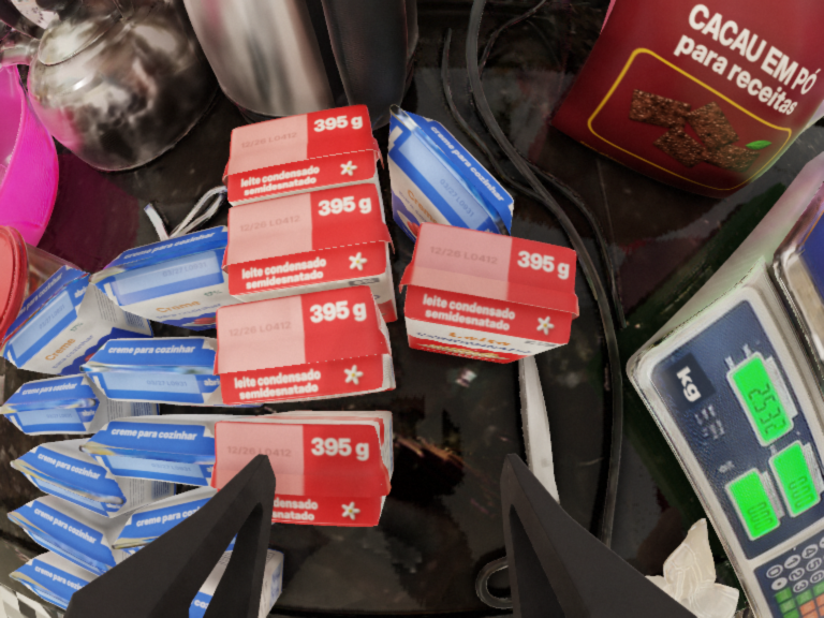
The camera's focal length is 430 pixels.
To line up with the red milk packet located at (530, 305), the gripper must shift right.
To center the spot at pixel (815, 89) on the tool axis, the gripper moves 0.254 m to the right and 0.144 m up.
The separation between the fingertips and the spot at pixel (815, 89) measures 0.314 m.
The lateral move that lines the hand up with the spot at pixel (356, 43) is 0.014 m to the left.
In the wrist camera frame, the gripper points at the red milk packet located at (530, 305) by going up.
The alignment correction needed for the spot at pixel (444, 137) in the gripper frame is 0.025 m to the right and 0.076 m up.
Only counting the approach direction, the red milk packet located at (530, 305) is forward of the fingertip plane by 0.056 m.
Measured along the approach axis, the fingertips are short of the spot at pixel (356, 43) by 0.102 m.
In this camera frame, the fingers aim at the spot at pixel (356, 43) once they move up.
